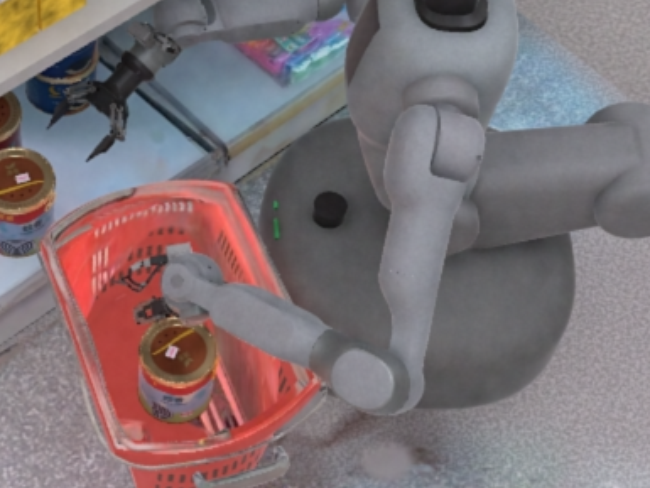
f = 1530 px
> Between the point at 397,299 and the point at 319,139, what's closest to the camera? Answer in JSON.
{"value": "point at 397,299"}
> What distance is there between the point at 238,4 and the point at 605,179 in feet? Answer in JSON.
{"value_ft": 2.3}
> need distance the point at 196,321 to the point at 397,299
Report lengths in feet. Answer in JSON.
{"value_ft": 1.2}
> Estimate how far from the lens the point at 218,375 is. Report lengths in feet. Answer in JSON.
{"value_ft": 9.1}
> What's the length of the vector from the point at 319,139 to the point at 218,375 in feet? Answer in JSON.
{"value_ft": 1.5}
